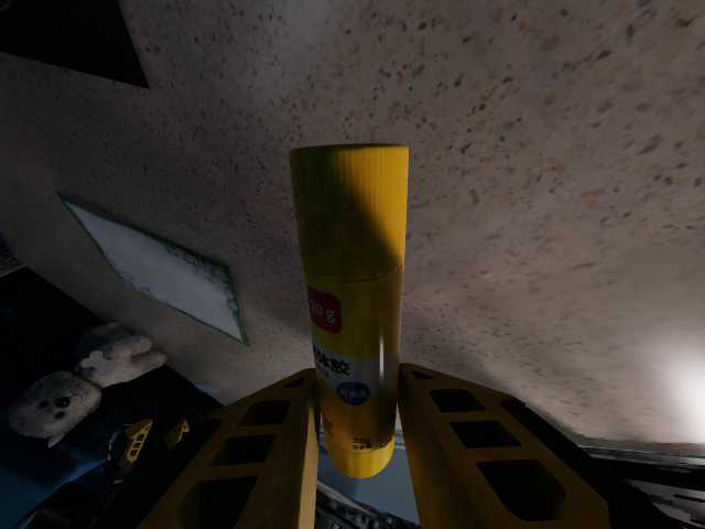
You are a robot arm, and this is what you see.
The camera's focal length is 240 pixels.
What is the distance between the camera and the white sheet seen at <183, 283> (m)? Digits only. 0.312
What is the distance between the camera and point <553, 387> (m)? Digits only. 0.180
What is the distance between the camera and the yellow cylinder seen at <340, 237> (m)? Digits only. 0.045
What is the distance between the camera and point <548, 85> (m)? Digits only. 0.089
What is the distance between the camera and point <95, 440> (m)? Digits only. 0.610
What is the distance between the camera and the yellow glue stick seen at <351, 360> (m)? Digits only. 0.057
